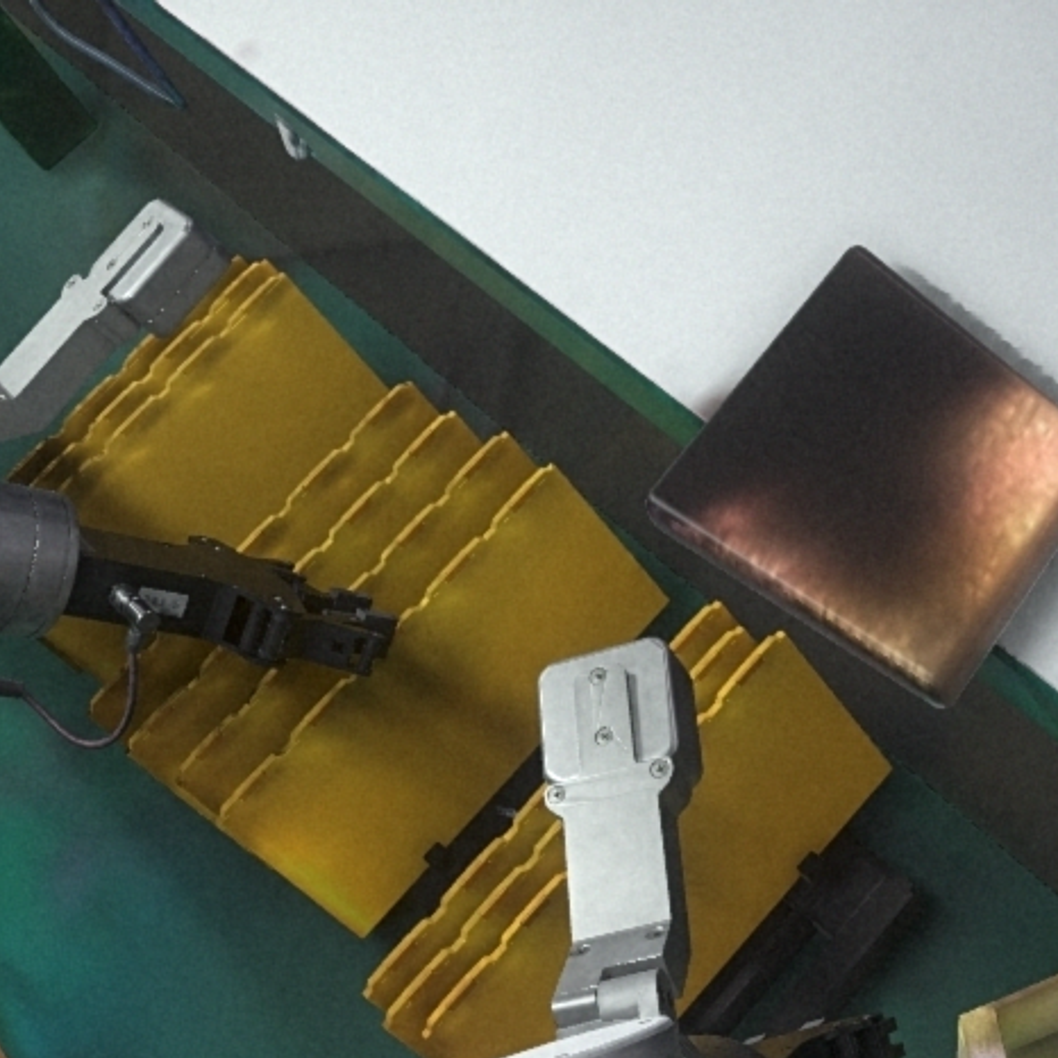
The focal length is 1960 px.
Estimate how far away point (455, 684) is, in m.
0.902
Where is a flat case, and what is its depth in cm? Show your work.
Position in the image: (854, 532)
Opposite edges: (789, 612), (998, 355)
Span in pixels = √((998 - 789)² + (612 - 355)²) = 331 px
Real span ≈ 7.6 cm
Distance from the camera = focal length · real span / span in pixels = 1960 · 7.6 / 331 = 45.0 cm
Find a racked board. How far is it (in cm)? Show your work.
Position in the image: (455, 720)
Opposite edges: (287, 878), (606, 527)
Span in pixels = √((606 - 287)² + (878 - 527)²) = 474 px
Real span ≈ 21.7 cm
Distance from the camera = focal length · real span / span in pixels = 1960 · 21.7 / 474 = 89.7 cm
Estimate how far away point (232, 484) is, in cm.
103.2
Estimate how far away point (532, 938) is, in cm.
78.7
